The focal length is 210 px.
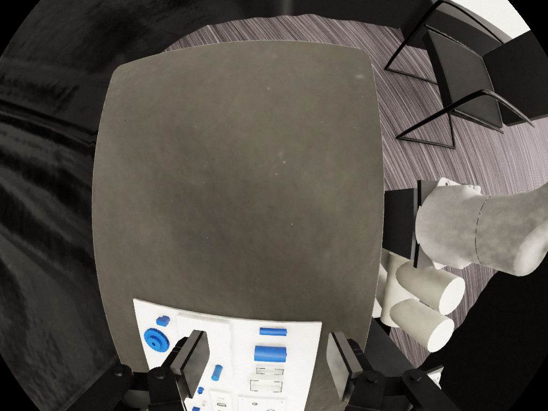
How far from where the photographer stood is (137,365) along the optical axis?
1.187ft

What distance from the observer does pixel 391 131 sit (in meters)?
1.081

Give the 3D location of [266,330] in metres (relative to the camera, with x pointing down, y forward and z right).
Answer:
(0.223, 0.337, -0.014)

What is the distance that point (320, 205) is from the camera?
0.350 meters

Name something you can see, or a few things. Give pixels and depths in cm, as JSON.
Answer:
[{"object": "chair", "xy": [481, 107], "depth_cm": 59.8}, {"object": "large blue gear", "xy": [158, 345], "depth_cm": 33.2}, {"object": "thick blue cylinder", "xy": [268, 354], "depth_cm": 32.0}]

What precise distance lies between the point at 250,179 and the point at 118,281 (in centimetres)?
36.3

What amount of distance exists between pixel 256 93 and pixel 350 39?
1283 millimetres

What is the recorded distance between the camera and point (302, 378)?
0.350 metres

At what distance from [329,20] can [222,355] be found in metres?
1.814

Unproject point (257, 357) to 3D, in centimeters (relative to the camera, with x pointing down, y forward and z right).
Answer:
(27.4, 31.8, -3.0)

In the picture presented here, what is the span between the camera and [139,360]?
36.1 centimetres

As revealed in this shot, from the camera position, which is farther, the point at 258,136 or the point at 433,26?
the point at 433,26

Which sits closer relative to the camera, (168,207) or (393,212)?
(168,207)

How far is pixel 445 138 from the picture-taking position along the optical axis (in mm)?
1075

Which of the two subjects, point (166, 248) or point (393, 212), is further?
point (393, 212)

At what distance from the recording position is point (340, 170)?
13.75 inches

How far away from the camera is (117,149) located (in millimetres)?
354

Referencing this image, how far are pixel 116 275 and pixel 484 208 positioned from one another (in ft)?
2.190
